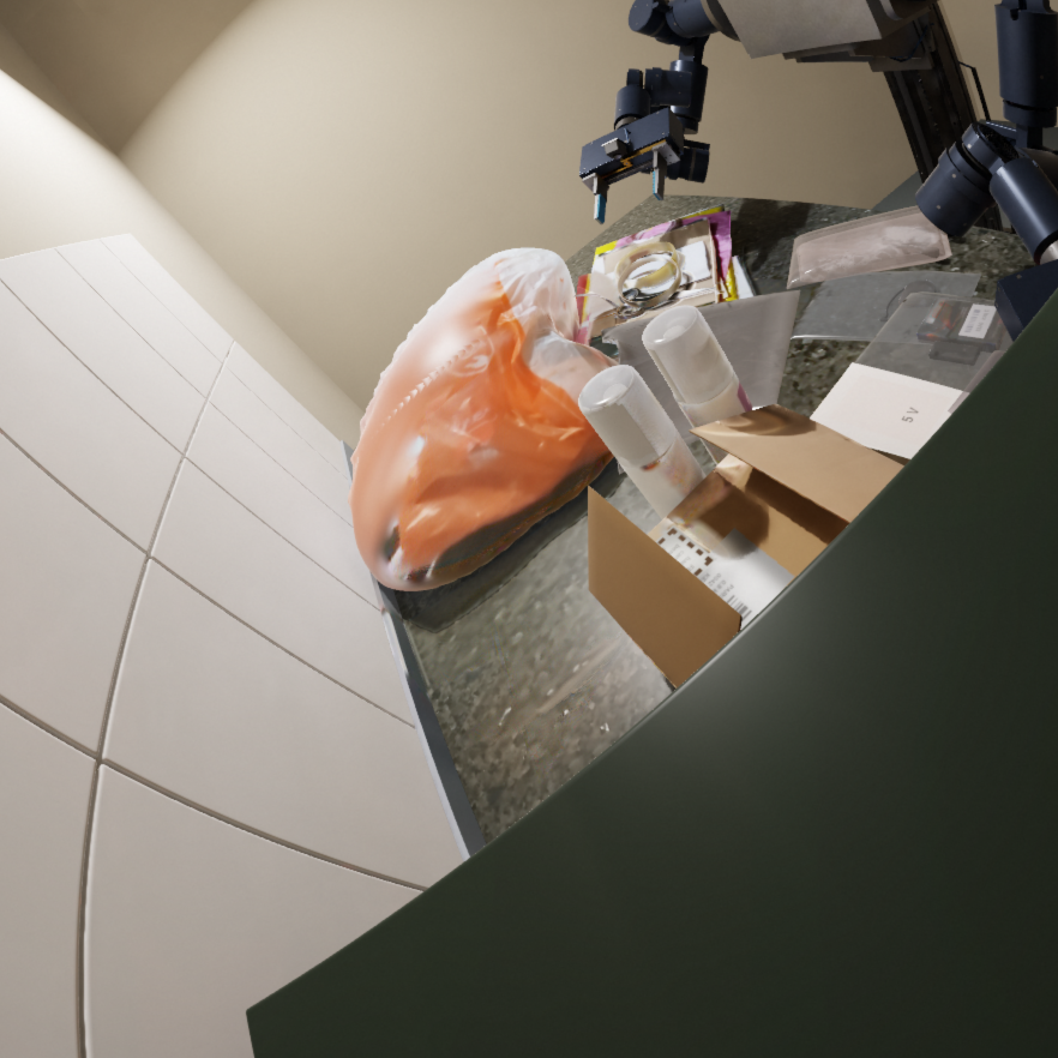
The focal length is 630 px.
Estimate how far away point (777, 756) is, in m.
0.153
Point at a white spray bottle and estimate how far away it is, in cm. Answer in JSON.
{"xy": [668, 491], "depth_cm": 49.2}
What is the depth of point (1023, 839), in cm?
10.5
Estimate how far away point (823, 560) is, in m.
0.182
